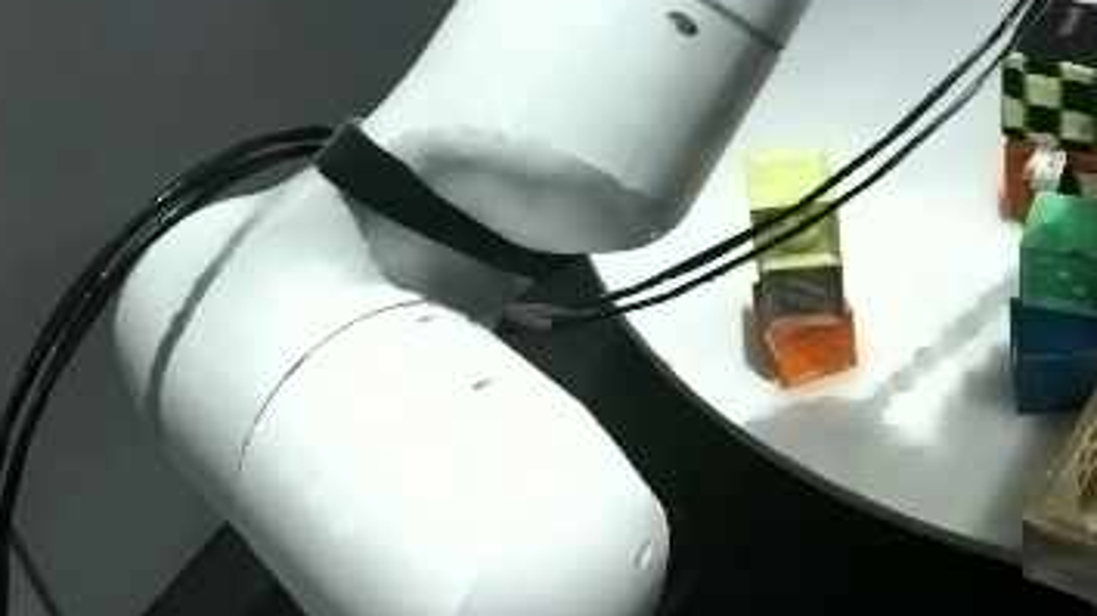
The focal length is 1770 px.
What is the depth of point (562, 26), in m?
0.59
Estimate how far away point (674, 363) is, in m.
1.21
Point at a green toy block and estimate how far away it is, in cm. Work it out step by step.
Pixel: (1058, 242)
Edge pixels: (1059, 309), (1076, 195)
Size in pixels = √((1076 - 1059)² + (309 - 195)²) = 115 px
Real size ≈ 7.5 cm
Depth = focal length × real size / size in pixels = 1770 × 7.5 / 115 = 115.4 cm
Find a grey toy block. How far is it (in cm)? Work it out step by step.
Pixel: (794, 295)
Edge pixels: (762, 301), (842, 293)
Size in pixels = √((842 - 762)² + (301 - 293)²) = 80 px
Real size ≈ 5.1 cm
Depth = focal length × real size / size in pixels = 1770 × 5.1 / 80 = 112.8 cm
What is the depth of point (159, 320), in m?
0.64
